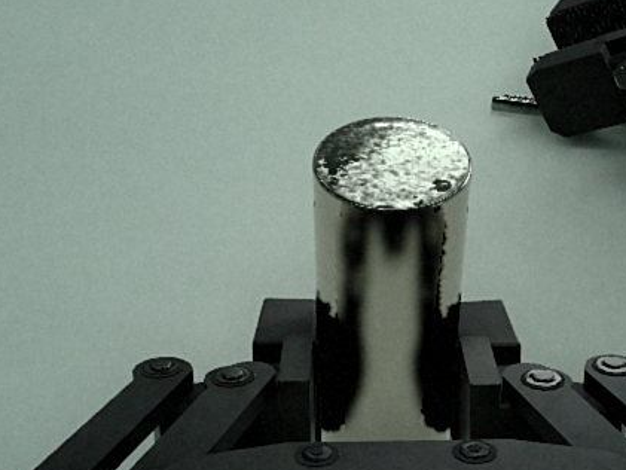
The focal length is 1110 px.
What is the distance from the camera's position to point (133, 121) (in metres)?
0.257

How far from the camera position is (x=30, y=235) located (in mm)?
226

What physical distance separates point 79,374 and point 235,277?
36 mm

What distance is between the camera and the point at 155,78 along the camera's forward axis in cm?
27.1

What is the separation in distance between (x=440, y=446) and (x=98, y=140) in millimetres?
154

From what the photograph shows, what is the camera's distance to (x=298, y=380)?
14.0 centimetres

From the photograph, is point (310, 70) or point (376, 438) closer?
point (376, 438)

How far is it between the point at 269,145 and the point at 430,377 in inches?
4.35

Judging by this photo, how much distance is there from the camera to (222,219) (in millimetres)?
229

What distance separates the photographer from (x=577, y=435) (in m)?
0.127

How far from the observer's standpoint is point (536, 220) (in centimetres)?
22.7

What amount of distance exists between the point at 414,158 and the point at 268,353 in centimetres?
3.5

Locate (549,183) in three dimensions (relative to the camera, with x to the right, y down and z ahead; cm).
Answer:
(5.1, -1.1, 23.6)

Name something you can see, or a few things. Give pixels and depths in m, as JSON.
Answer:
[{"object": "cotter pin", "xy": [506, 100], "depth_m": 0.254}, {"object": "thick silver metal pin", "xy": [396, 192], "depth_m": 0.130}]

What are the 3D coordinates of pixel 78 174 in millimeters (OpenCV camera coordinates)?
(-51, -13, 241)

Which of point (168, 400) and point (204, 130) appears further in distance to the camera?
point (204, 130)

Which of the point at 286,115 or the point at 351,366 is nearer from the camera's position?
the point at 351,366

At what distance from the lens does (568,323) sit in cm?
20.4
